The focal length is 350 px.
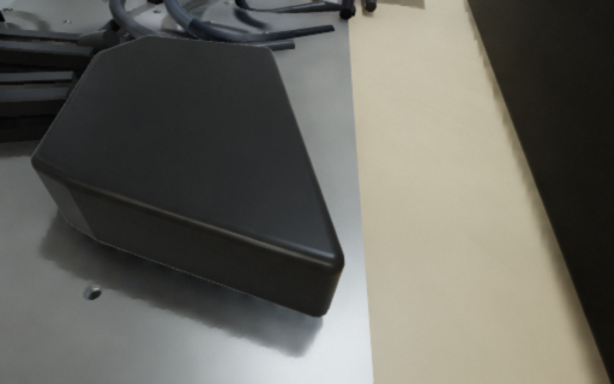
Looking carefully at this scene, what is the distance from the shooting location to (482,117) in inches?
8.41

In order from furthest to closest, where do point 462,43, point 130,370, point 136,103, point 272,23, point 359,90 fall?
point 462,43 > point 272,23 > point 359,90 > point 136,103 > point 130,370

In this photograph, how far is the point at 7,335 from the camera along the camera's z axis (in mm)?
97

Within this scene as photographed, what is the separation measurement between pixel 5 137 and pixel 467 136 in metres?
0.218

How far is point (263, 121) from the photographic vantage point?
0.393 feet

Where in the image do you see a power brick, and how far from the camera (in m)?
[232,197], 0.095 m

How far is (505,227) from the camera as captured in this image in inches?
6.07

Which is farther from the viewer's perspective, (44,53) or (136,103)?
(44,53)

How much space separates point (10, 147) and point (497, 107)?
0.845 feet

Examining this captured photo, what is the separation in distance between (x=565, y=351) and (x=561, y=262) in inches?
1.57

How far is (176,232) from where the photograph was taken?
0.094 meters

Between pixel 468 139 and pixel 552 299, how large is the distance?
0.310ft

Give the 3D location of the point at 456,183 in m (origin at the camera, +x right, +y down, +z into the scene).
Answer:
(0.072, -0.004, 0.170)

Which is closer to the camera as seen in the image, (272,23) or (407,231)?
(407,231)

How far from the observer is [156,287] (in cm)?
11.1

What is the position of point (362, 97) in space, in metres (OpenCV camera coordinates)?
(0.034, -0.057, 0.213)

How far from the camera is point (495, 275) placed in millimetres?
137

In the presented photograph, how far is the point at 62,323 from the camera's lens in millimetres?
101
